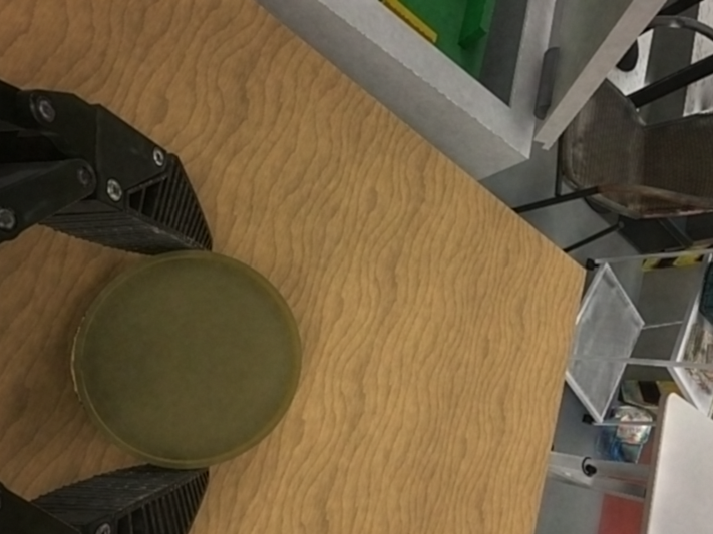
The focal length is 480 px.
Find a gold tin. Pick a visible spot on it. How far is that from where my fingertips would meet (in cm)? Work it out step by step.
Where the fingertips would meet: pixel (206, 357), depth ≈ 19.6 cm
Gold tin: pixel (234, 356), depth ≈ 17.3 cm
Forward = object depth - fingertip depth = 17.3 - 19.6 = -2.3 cm
Right of the fingertips ≈ 1.8 cm
Down from the fingertips ≈ -0.2 cm
Distance = √(forward² + right² + down²) = √((-2.3)² + 1.8² + (-0.2)²) = 2.9 cm
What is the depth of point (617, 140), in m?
1.44
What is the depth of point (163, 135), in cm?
20.1
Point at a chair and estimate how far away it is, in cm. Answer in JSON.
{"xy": [606, 159], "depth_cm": 139.1}
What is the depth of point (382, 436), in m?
0.25
